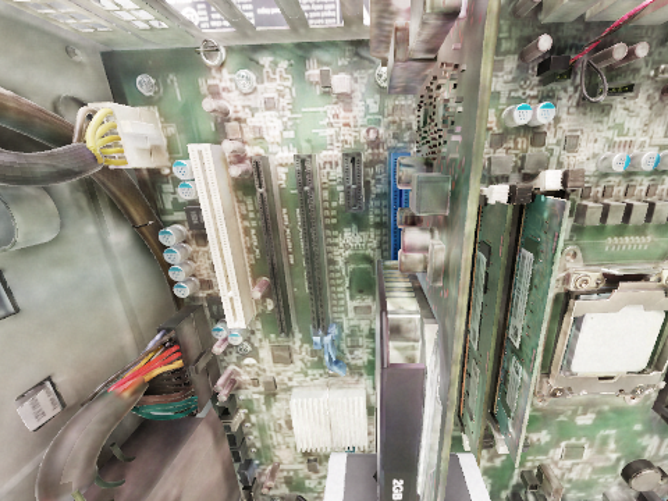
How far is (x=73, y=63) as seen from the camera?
0.382ft

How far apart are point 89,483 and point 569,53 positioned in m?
0.235

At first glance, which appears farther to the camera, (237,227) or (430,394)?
(237,227)

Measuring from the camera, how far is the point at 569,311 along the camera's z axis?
120mm

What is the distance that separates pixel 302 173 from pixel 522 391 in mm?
143

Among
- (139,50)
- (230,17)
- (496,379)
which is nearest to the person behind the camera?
(230,17)

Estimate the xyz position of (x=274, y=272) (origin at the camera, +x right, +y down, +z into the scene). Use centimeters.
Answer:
(-2.5, 1.0, 13.3)

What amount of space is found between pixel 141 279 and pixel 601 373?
0.810ft

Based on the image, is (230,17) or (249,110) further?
(249,110)

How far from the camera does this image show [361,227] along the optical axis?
131 millimetres

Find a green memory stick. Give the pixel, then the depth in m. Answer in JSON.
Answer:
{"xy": [522, 329], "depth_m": 0.115}

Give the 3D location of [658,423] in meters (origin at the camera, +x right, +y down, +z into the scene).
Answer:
(0.209, 0.111, 0.143)

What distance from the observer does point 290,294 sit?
148mm

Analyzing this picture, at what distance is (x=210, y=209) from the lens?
124 millimetres

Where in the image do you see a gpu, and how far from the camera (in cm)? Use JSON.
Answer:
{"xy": [444, 45], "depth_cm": 5.4}

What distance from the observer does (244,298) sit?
141 mm

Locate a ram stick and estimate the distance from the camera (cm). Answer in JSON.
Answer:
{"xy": [483, 336], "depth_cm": 11.4}

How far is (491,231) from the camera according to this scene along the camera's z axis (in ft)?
0.338

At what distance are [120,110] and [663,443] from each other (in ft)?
1.136

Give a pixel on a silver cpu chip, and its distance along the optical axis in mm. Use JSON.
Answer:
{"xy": [619, 336], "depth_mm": 121}

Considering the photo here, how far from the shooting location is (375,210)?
128mm
